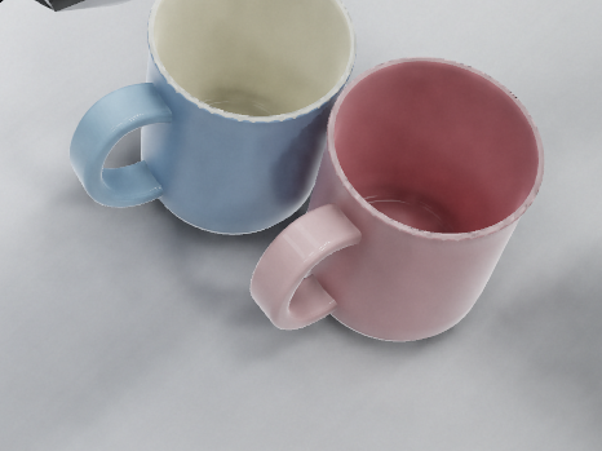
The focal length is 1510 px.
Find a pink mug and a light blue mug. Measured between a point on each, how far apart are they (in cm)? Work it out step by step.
Pink mug: at (403, 145), depth ~ 62.3 cm
Light blue mug: at (286, 29), depth ~ 62.7 cm
Difference in the image plane ~ 6.8 cm
Depth difference = 62.7 - 62.3 = 0.4 cm
Distance = sqrt(difference in the image plane**2 + depth difference**2) = sqrt(6.8**2 + 0.4**2) = 6.8 cm
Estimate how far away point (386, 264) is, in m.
0.56
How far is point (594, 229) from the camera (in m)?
0.65
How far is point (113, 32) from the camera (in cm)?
69.5
